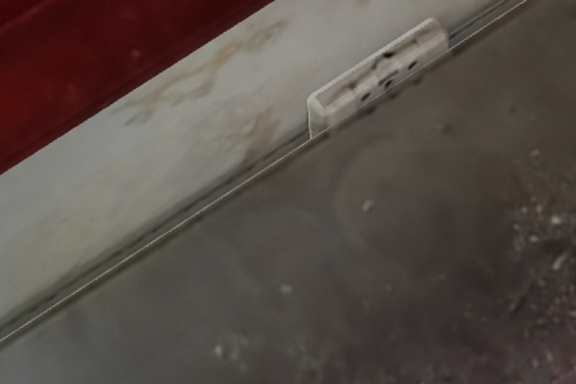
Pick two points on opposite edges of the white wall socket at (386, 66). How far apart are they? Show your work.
True size ≈ 8.4 cm
Edges: (308, 117), (445, 29)
Size in the image = √((445 − 308)² + (117 − 29)²) = 163 px
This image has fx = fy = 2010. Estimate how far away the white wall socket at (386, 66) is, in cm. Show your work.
Depth = focal length × true size ÷ size in the image = 2010 × 8.4 ÷ 163 = 103.6 cm
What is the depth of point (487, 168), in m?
1.012
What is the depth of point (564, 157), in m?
1.015
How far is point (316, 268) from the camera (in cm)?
98.5
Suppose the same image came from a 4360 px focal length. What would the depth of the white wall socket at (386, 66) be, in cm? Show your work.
Depth = focal length × true size ÷ size in the image = 4360 × 8.4 ÷ 163 = 224.7 cm
